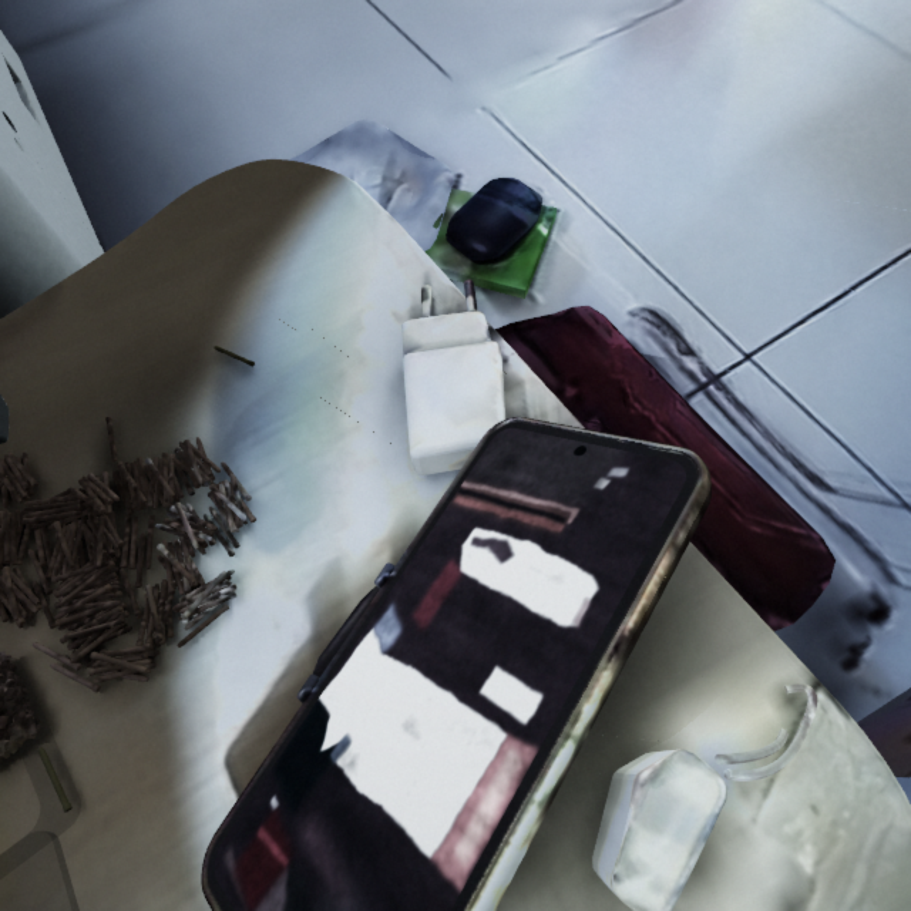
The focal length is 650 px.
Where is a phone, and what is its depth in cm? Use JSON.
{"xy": [461, 654], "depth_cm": 16.7}
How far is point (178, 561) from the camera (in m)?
0.227
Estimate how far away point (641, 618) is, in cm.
14.9
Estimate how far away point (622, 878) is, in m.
0.148
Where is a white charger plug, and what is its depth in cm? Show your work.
Location: (450, 349)
Edges: (404, 380), (502, 373)
Apparent span = √((502 − 404)² + (380 − 373)²) = 98 px
Actual span ≈ 3.6 cm
Distance = focal length × actual span / apparent span = 650 × 3.6 / 98 = 23.9 cm
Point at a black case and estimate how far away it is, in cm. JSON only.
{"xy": [486, 227], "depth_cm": 56.1}
